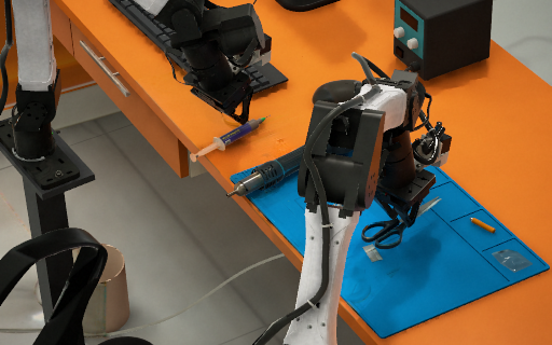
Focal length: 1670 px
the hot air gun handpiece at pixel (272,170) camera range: 2.66 m
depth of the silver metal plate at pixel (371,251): 2.55 m
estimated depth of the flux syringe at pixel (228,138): 2.77 m
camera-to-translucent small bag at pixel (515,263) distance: 2.51 m
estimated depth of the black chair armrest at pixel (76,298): 2.79 m
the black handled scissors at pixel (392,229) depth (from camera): 2.52 m
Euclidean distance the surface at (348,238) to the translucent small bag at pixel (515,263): 0.46 m
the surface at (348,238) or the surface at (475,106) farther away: the surface at (475,106)
